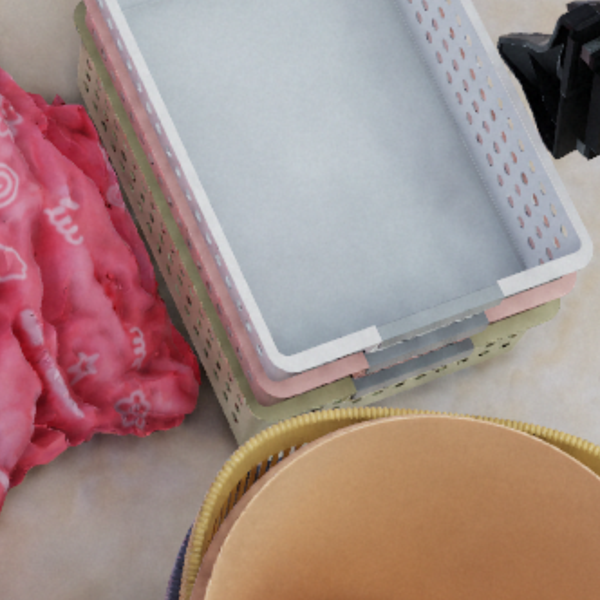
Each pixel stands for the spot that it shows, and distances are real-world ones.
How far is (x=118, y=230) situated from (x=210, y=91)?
0.104 meters

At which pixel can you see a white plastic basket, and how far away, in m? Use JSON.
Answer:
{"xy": [313, 42], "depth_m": 1.656}

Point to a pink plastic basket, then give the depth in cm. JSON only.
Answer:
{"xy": [250, 358], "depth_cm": 152.1}

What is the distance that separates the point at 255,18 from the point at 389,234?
162mm

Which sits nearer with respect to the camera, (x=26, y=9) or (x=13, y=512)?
(x=13, y=512)

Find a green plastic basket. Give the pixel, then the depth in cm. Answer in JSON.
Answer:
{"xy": [418, 371], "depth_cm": 158.2}

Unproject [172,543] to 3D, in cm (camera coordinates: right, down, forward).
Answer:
(-7.6, 14.4, 160.4)

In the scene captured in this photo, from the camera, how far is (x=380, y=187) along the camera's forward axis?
162.5 cm

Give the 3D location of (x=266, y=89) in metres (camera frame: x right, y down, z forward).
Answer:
(-0.020, -0.128, 1.638)

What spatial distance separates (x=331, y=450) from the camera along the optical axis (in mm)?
1257

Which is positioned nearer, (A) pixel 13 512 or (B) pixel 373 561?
(B) pixel 373 561

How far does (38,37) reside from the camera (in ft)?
5.642

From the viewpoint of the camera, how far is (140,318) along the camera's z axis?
161.9 centimetres

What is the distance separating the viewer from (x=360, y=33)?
166.4 centimetres

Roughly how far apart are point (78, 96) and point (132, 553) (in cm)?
30.3

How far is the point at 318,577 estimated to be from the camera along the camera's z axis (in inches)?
56.36

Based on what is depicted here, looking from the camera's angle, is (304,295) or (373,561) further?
(304,295)

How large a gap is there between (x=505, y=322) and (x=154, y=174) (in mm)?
226

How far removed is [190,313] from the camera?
5.347 feet

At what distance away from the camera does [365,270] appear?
1602 mm
